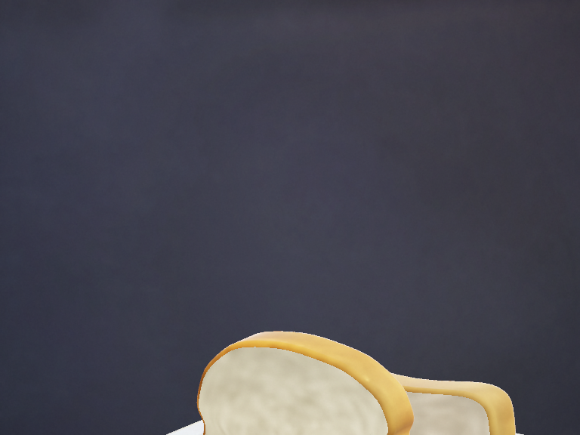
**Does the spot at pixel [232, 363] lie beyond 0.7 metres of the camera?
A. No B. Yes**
A

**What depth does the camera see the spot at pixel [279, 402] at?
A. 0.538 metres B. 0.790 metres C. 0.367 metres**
A

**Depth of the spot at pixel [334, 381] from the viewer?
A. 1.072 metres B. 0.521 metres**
B

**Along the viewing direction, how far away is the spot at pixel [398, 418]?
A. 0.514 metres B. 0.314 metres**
A

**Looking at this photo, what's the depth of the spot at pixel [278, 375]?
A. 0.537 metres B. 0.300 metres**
A

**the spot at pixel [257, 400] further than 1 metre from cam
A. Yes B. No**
B

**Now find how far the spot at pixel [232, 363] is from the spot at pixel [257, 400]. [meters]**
0.017 metres

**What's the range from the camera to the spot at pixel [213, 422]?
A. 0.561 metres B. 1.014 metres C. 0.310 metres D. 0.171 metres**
A

